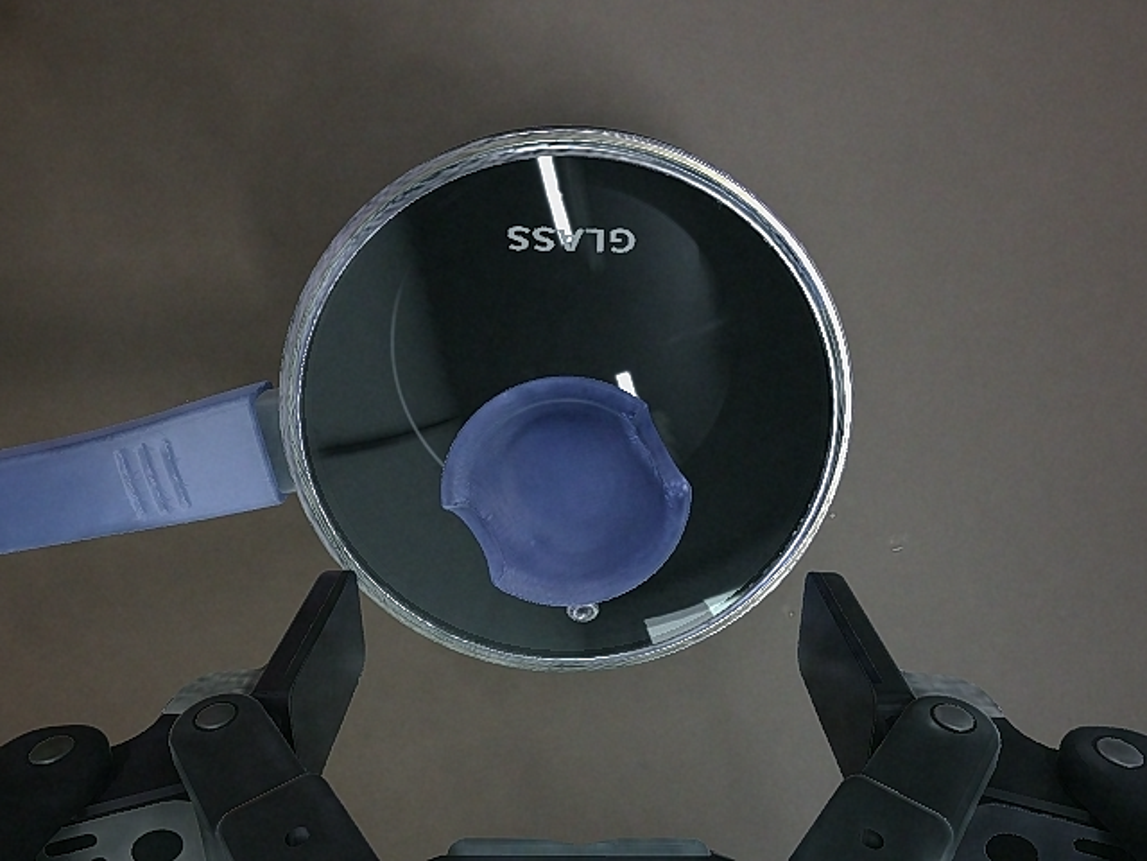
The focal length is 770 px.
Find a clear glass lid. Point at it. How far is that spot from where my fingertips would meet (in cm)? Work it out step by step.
Where the fingertips would meet: pixel (580, 580), depth ≈ 16.2 cm
Clear glass lid: pixel (560, 372), depth ≈ 20.9 cm
Forward = object depth − fingertip depth = 20.9 − 16.2 = 4.7 cm
Right of the fingertips ≈ -0.5 cm
Down from the fingertips ≈ -4.7 cm
Distance = √(forward² + right² + down²) = √(4.7² + (-0.5)² + (-4.7)²) = 6.7 cm
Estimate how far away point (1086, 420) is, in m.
0.324
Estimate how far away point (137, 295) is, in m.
0.307
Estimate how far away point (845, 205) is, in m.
0.294
